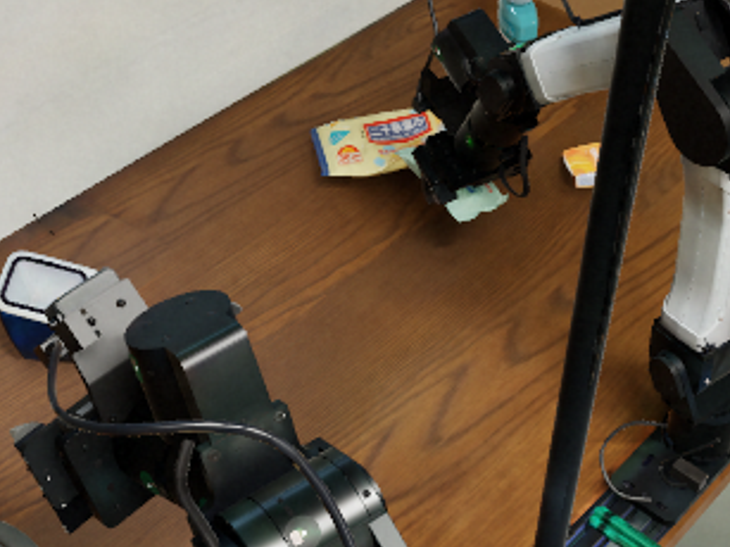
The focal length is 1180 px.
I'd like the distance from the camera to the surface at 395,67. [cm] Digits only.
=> 163
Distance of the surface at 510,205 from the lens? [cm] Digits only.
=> 142
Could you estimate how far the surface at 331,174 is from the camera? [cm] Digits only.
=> 141
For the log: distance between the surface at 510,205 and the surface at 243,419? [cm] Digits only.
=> 88
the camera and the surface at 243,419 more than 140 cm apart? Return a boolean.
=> False
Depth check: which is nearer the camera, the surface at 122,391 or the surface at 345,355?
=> surface at 122,391
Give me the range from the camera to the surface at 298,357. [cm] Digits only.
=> 125
